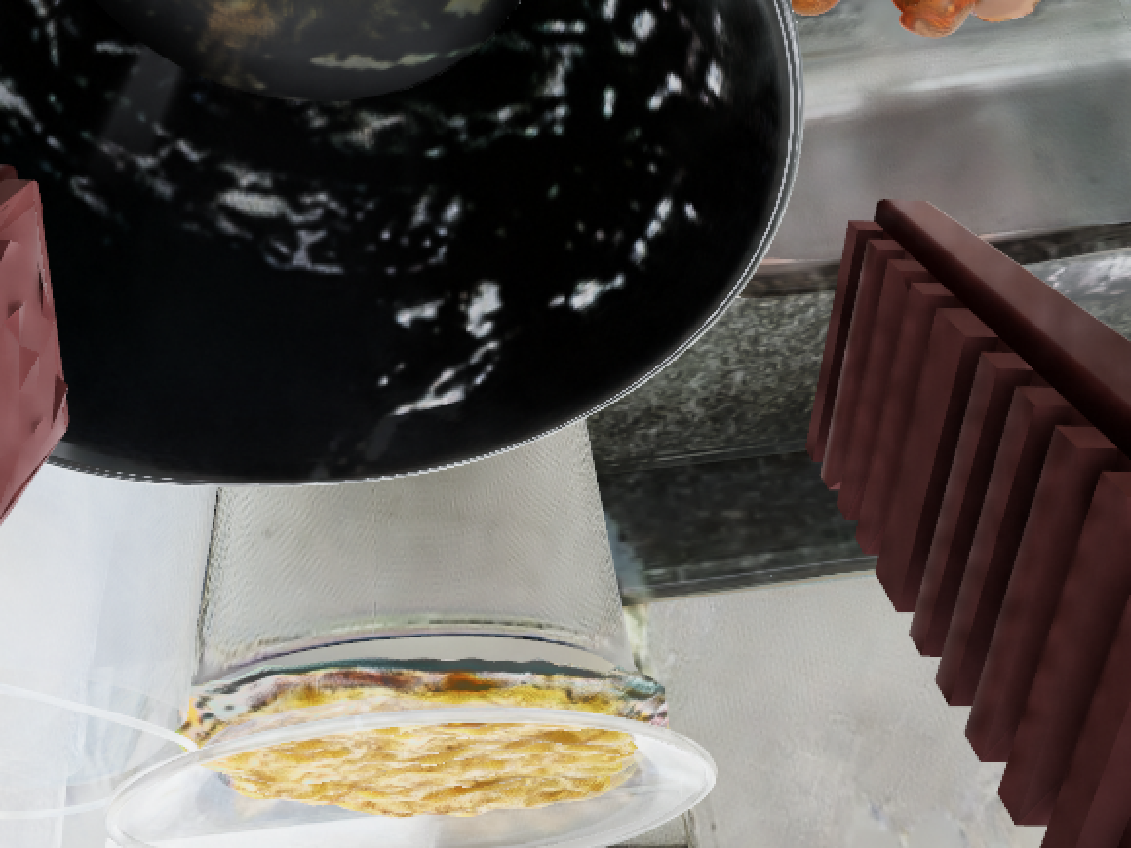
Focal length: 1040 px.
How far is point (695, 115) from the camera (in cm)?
26.6
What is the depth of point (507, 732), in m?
0.361
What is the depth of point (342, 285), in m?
0.339
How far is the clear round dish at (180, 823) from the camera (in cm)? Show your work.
True span ~ 21.7 cm
Opposite edges: (115, 788), (711, 788)
Apparent span = 711 - 115 = 596 px
Depth = focal length * true span / apparent span = 1040 * 21.7 / 596 = 37.9 cm
